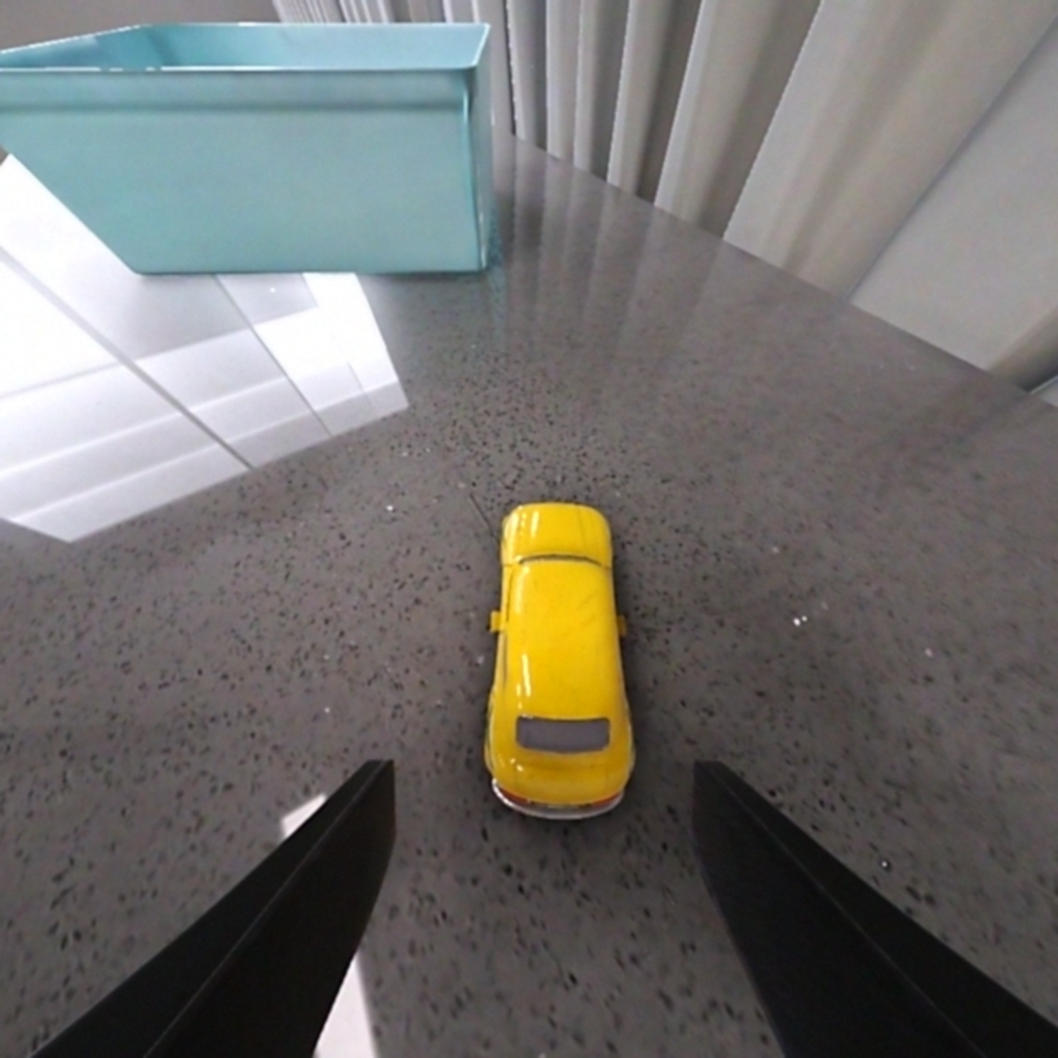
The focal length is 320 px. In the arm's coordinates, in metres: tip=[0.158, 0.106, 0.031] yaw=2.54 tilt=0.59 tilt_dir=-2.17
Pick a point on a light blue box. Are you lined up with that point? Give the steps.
Light blue box: at (358, 152)
Where the gripper would land: (540, 783)
Offset right in the picture: about -0.114 m
Offset up in the picture: about 0.333 m
Picture right, in the arm's axes = (cos(yaw), sin(yaw)) = (cos(2.54), sin(2.54)) = (-0.824, 0.566)
Picture up, in the arm's axes = (-sin(yaw), cos(yaw)) = (-0.566, -0.824)
Move = offset right * picture right + offset up * picture up = -0.114 * (-0.824, 0.566) + 0.333 * (-0.566, -0.824) = (-0.095, -0.339) m
New position = tip + move = (0.158, 0.106) + (-0.095, -0.339) = (0.063, -0.233) m
Distance to move = sqrt((-0.095)^2 + (-0.339)^2) = 0.352 m
Lined up (within 0.02 m)? 0.352 >= 0.02, so no
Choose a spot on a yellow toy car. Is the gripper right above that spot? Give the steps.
Yellow toy car: at (548, 550)
Where the gripper would land: (540, 783)
Offset right in the picture: about 0.004 m
Offset up in the picture: about 0.068 m
Picture right, in the arm's axes = (cos(yaw), sin(yaw)) = (cos(2.54), sin(2.54)) = (-0.824, 0.566)
Picture up, in the arm's axes = (-sin(yaw), cos(yaw)) = (-0.566, -0.824)
Move = offset right * picture right + offset up * picture up = 0.004 * (-0.824, 0.566) + 0.068 * (-0.566, -0.824) = (-0.042, -0.054) m
New position = tip + move = (0.158, 0.106) + (-0.042, -0.054) = (0.116, 0.052) m
Distance to move = sqrt((-0.042)^2 + (-0.054)^2) = 0.068 m
Lined up (within 0.02 m)? 0.068 >= 0.02, so no
